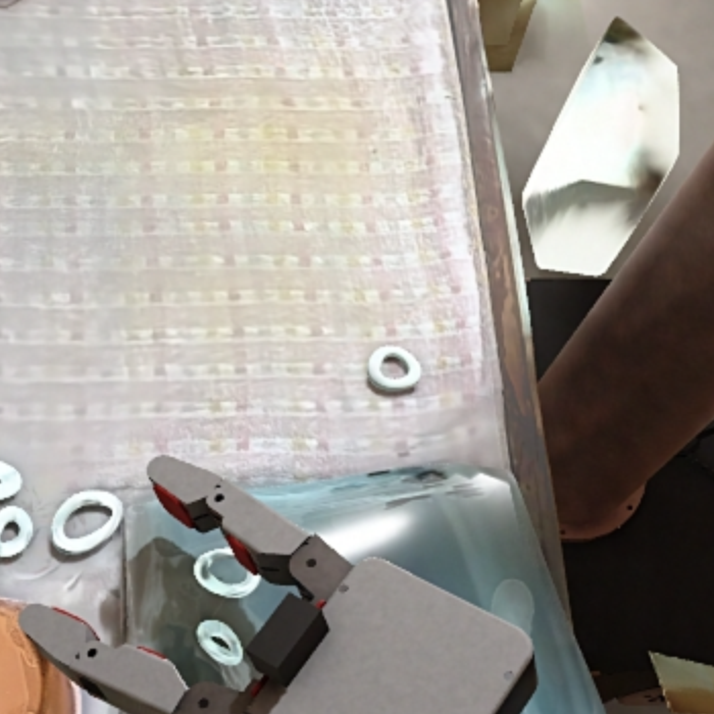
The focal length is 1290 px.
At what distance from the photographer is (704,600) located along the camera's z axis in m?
1.46

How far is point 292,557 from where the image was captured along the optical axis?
72.7 cm

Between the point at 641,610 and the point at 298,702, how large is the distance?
0.86 meters

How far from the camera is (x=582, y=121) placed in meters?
1.78

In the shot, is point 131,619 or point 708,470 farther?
point 708,470

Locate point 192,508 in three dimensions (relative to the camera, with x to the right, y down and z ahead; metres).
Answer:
(-0.100, 0.092, 0.773)

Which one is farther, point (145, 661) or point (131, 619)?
point (131, 619)

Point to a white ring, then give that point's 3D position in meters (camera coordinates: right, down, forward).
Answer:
(11, 474), at (-0.231, 0.078, 0.841)

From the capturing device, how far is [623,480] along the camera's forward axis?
133.8cm

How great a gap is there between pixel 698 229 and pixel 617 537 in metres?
0.55

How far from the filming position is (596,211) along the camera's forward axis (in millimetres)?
1768

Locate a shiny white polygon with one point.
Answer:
(623, 172)

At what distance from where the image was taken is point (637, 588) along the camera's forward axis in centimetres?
145.3

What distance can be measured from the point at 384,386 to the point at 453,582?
15.4 cm

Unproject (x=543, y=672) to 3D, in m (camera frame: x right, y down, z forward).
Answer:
(0.121, 0.205, 0.833)

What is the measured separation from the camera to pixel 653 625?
4.715 ft

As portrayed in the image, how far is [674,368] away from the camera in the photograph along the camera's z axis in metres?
1.13

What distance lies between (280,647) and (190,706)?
0.207 ft

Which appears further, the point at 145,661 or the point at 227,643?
the point at 227,643
